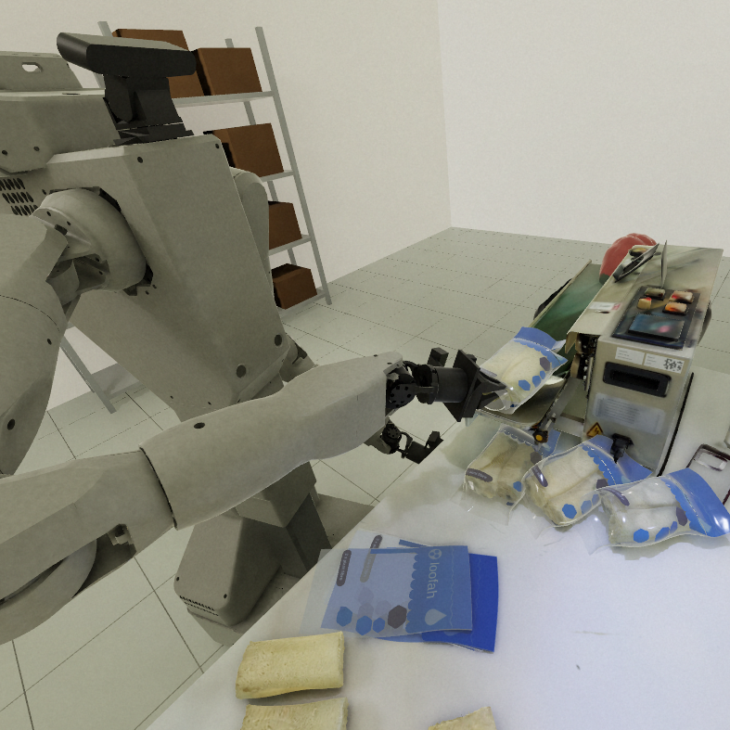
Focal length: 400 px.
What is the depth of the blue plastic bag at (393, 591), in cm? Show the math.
True span: about 25.9 cm
Edges: (308, 594), (471, 589)
Apparent span = sqrt((471 - 308)^2 + (594 - 589)^2) = 163 px
Distance = focal length * true span / apparent span = 400 * 25.9 / 163 = 63.6 cm
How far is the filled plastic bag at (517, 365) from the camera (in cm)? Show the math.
True span: about 11.2 cm
Edges: (501, 347), (539, 389)
Apparent span = sqrt((539 - 501)^2 + (389 - 347)^2) = 57 px
Distance = focal length * true span / apparent span = 400 * 11.2 / 57 = 78.6 cm
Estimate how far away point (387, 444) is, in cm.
118.2
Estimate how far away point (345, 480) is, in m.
1.895
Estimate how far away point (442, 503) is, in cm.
76.7
